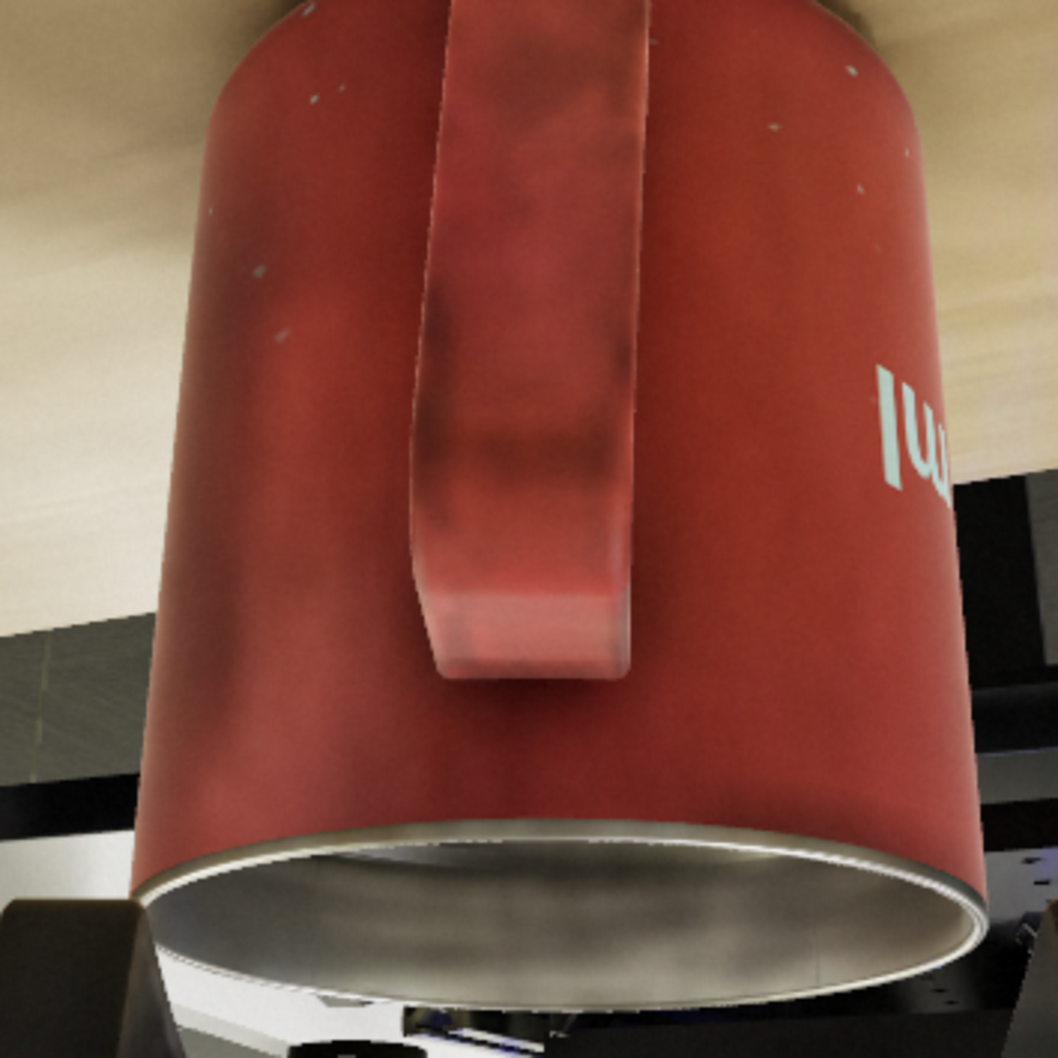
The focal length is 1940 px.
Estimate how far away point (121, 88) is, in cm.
22.5
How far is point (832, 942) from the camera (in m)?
0.219
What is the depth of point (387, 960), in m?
0.227
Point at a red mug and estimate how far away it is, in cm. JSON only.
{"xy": [599, 381], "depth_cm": 14.0}
